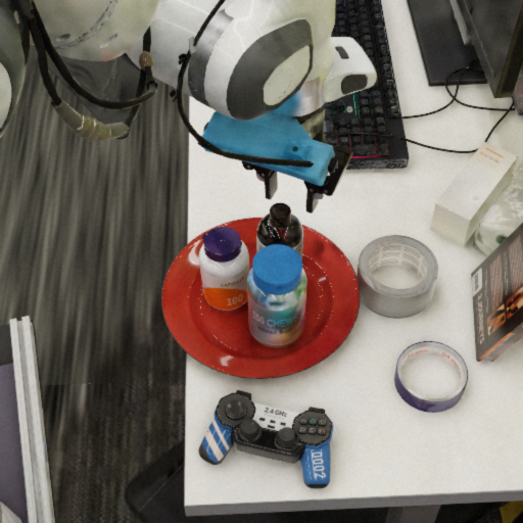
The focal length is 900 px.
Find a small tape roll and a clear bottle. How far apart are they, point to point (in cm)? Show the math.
Small tape roll: pixel (427, 407), depth ≈ 107.8 cm
Clear bottle: pixel (278, 323), depth ≈ 109.4 cm
Difference in the image plane ≈ 20.5 cm
Depth difference = 109.4 - 107.8 = 1.6 cm
Straight-line distance = sqrt(difference in the image plane^2 + depth difference^2) = sqrt(20.5^2 + 1.6^2) = 20.6 cm
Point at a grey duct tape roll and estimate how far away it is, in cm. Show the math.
Position in the image: (395, 299)
Edges: (389, 317), (403, 236)
Size in pixels = sqrt((403 - 389)^2 + (317 - 236)^2) = 82 px
Physical size ≈ 11.2 cm
Depth = focal length * physical size / size in pixels = 900 * 11.2 / 82 = 122.9 cm
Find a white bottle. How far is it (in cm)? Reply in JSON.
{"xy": [227, 293], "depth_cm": 114.6}
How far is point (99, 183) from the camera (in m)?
2.326
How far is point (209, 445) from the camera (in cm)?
104.0
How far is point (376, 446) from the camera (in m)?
1.061
